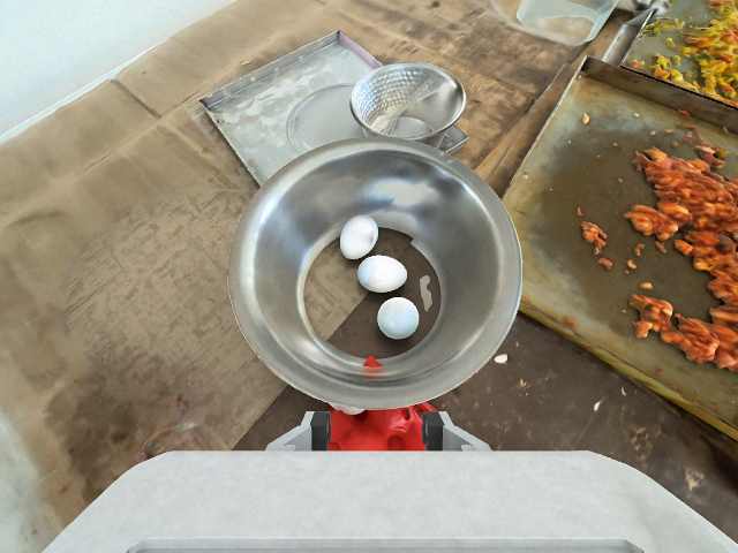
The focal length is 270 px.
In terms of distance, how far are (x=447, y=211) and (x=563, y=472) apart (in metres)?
0.237

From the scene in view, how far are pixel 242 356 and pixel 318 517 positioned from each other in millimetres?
271

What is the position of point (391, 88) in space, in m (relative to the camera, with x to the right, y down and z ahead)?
(0.034, -0.286, 0.408)

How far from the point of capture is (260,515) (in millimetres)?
85

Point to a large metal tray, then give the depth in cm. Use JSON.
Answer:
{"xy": [615, 260], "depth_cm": 34.9}

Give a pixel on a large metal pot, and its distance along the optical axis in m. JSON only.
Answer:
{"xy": [488, 241], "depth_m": 0.245}

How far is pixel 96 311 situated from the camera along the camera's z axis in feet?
1.155

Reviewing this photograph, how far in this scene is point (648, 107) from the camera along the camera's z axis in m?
0.432

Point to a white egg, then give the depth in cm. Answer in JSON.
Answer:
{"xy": [359, 233], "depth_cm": 32.3}

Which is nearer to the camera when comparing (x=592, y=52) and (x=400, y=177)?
(x=400, y=177)

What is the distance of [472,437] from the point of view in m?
0.136

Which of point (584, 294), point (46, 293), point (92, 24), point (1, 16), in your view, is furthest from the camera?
point (92, 24)

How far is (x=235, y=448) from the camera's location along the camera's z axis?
290 millimetres

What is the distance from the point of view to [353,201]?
32.7cm

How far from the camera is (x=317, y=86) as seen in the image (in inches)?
18.76

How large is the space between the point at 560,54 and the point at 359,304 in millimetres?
572

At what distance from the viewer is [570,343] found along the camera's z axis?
0.318 m

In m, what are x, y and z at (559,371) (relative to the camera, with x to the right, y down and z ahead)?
(0.218, 0.109, 0.308)

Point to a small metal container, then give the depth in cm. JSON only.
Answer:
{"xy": [403, 96], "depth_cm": 41.9}

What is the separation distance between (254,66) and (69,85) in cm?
35.7

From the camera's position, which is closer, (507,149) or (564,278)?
(564,278)
